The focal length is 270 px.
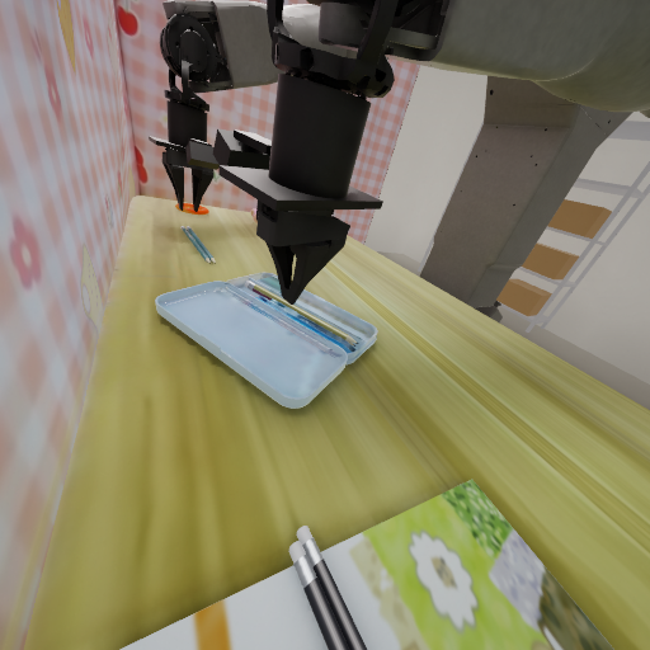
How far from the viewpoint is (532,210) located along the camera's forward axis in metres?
0.58

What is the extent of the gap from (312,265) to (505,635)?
0.752ft

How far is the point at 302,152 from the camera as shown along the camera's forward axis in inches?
6.30

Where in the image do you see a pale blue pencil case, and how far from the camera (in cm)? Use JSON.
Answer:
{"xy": [291, 382], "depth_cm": 24.5}

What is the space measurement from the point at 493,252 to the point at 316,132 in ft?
2.00

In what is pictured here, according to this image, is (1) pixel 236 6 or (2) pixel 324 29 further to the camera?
(1) pixel 236 6

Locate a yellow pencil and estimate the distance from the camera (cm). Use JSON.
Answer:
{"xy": [343, 335], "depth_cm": 32.5}

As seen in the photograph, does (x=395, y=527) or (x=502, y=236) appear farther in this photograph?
(x=502, y=236)

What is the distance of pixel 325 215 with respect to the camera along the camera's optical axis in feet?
0.60

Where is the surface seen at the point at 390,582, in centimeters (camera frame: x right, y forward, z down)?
(3.3, 13.7, 13.0)

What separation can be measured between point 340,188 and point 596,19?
165 mm

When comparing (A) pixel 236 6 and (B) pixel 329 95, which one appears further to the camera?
(A) pixel 236 6

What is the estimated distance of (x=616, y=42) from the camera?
0.561 feet

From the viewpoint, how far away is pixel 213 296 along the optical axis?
33.8 cm

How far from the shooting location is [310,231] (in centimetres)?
18.2

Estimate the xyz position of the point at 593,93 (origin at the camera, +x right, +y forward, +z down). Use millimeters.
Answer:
(208, 211, -180)

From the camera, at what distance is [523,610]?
0.462ft

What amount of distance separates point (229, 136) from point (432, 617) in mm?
335

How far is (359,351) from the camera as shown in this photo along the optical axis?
0.31 metres

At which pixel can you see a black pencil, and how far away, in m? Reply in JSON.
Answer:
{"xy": [300, 560], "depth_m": 0.130}
